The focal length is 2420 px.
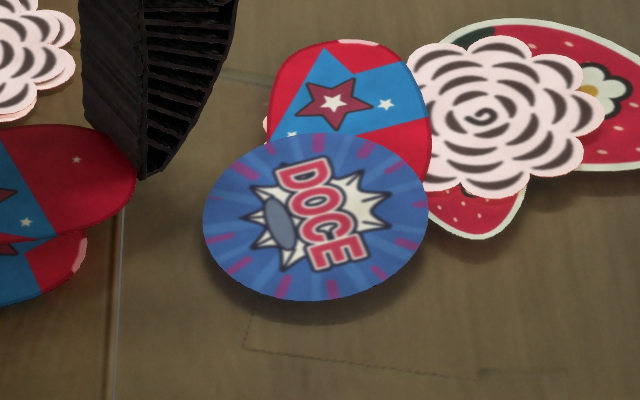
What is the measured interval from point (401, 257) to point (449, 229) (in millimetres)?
16

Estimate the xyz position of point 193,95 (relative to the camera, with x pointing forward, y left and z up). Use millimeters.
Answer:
(531, 28, 23)

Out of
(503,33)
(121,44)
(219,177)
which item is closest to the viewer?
(121,44)

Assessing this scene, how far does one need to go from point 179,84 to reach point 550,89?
96 mm

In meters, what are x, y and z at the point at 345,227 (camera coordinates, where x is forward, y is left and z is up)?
(0.538, -0.006, -0.006)

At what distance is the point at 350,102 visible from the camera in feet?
1.86

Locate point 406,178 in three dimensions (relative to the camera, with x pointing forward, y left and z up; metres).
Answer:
(0.547, -0.020, 0.005)

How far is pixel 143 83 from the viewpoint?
1.691ft

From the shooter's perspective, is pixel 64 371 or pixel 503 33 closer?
pixel 64 371

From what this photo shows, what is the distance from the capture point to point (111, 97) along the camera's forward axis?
53.0 centimetres

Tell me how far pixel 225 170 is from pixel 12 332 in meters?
0.06

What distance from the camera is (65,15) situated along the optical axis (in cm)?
60.6

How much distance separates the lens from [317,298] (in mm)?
525

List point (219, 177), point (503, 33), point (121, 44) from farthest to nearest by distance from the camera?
point (503, 33)
point (219, 177)
point (121, 44)

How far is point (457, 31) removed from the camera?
591 mm

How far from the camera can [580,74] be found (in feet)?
1.87

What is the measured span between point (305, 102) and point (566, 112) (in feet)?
0.20

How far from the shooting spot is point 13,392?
0.52m

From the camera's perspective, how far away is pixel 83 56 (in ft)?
1.75

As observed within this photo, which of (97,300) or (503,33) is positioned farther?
(503,33)

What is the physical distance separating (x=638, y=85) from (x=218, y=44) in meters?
0.11

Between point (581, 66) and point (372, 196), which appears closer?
point (372, 196)
